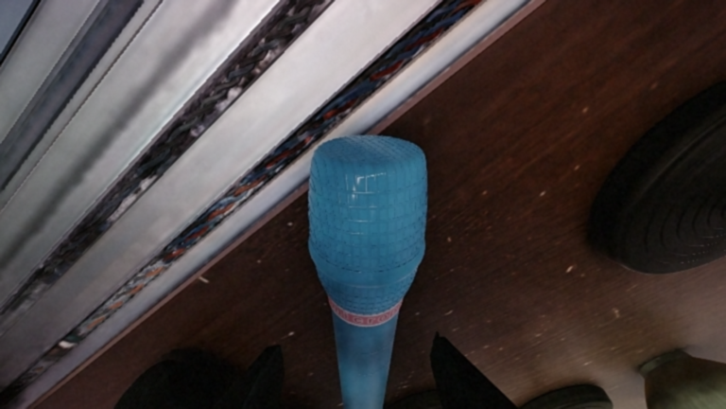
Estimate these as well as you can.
I want to know how far the blue microphone seen at x=373, y=275 is from the camera.
The depth is 6.9 cm.

How far into the scene is the spot at x=470, y=349, counting from the camera?
Roughly 18.7 cm from the viewpoint.

Between the spot at x=128, y=185 and the spot at x=611, y=268, how much farther out is the latter?
Something like 6.2 cm.

how much farther is the spot at x=217, y=264 compared to the spot at x=478, y=58
Close to 3.3 cm.

Which is closer to the camera if you compare the spot at x=480, y=321 and the spot at x=440, y=382?
The spot at x=440, y=382 is nearer.

